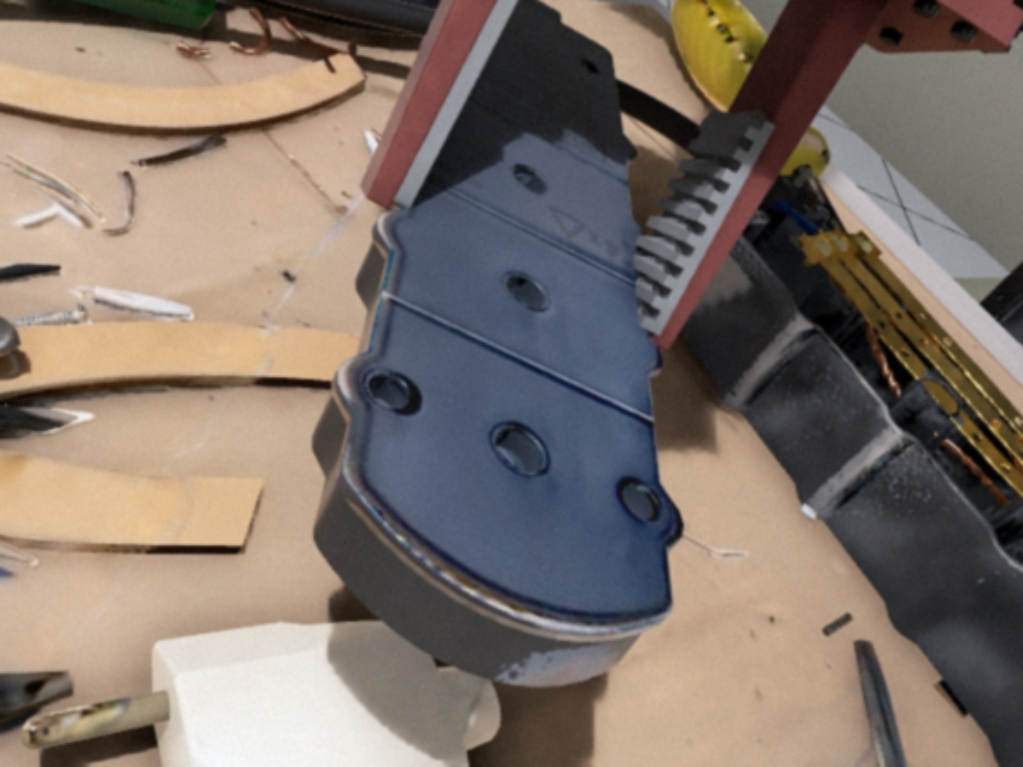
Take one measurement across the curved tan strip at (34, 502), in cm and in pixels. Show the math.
Actual span ~ 1.6 cm
Opposite edges: (28, 548), (41, 457)
Span in pixels = sqrt((41 - 28)**2 + (548 - 457)**2) = 92 px
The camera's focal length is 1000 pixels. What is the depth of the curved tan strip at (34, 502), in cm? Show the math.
Depth = focal length * actual span / span in pixels = 1000 * 1.6 / 92 = 17.4 cm
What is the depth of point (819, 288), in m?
0.255
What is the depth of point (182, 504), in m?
0.175
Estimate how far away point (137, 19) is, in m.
0.281
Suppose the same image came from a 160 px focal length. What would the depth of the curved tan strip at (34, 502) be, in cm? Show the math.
Depth = focal length * actual span / span in pixels = 160 * 1.6 / 92 = 2.8 cm
